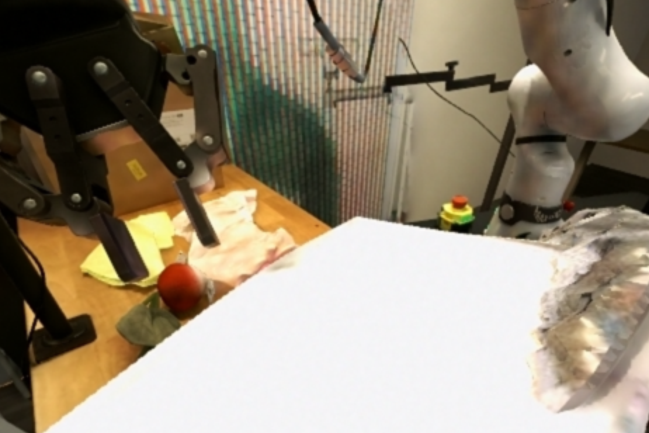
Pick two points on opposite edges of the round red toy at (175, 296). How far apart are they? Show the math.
Actual span ≈ 14.6 cm
Edge pixels: (130, 342), (200, 272)
Span in pixels = √((200 - 130)² + (342 - 272)²) = 99 px
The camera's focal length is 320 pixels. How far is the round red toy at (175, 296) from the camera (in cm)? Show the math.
Distance = focal length × actual span / span in pixels = 320 × 14.6 / 99 = 47.2 cm
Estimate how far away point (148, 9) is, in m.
1.049
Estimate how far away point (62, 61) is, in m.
0.161
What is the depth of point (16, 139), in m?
0.166
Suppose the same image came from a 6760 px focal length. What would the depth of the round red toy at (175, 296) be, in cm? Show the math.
Distance = focal length × actual span / span in pixels = 6760 × 14.6 / 99 = 996.9 cm
